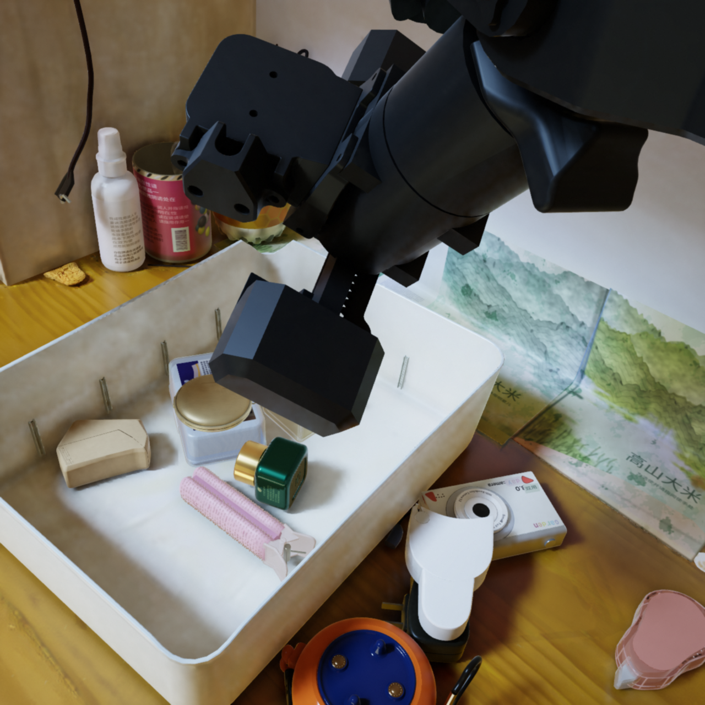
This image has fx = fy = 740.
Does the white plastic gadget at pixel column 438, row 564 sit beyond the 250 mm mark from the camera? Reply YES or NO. YES
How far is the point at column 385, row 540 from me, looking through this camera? 525 mm
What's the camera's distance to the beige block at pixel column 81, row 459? 521 mm
